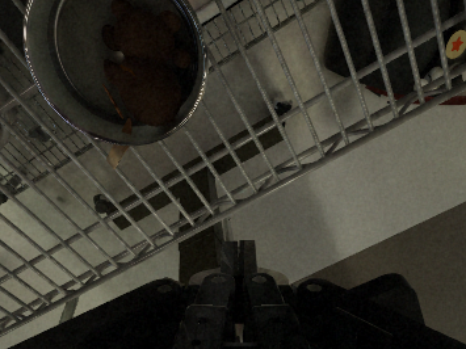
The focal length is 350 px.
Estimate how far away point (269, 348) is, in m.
0.083
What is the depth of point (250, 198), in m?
0.283
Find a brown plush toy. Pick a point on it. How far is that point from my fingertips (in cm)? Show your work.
Where the fingertips would meet: pixel (238, 259), depth ≈ 16.9 cm
Brown plush toy: pixel (134, 36), depth ≈ 18.9 cm
Forward = object depth - fingertip depth = 18.9 - 16.9 = 2.0 cm
Right of the fingertips ≈ -5.6 cm
Down from the fingertips ≈ -11.9 cm
Straight-line distance = sqrt(forward^2 + right^2 + down^2) = sqrt(2.0^2 + (-5.6)^2 + (-11.9)^2) = 13.3 cm
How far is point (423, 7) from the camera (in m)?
0.734
